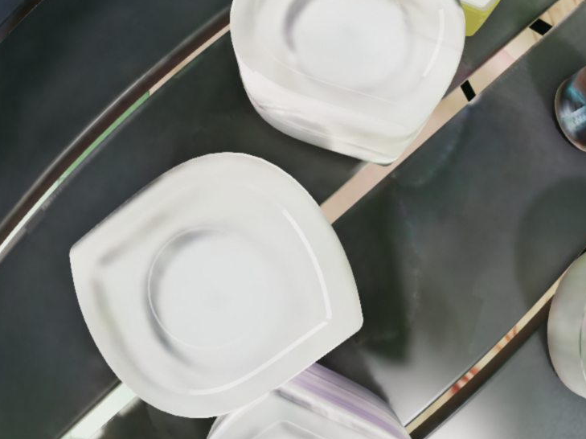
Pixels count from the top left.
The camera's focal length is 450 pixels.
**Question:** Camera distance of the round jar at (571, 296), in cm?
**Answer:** 10.5 centimetres.

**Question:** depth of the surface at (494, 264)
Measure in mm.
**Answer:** 119 millimetres.

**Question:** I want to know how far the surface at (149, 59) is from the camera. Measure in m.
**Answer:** 0.128 metres.

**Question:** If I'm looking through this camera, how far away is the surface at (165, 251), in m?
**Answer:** 0.084 metres.

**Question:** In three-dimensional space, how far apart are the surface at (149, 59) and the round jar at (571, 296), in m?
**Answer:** 0.141 metres.

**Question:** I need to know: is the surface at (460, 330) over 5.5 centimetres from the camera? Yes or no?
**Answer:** Yes.

